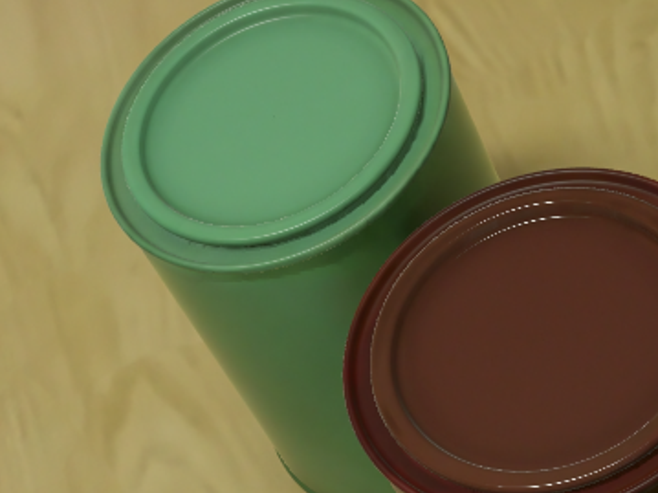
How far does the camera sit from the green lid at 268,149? The camera is 0.614 m from the green lid at 268,149.
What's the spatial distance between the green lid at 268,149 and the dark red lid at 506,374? Around 0.108 m, point to point.
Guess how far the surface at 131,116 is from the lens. The surface at 131,116 sits about 0.633 m away.
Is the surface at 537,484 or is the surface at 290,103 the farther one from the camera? Probably the surface at 290,103.
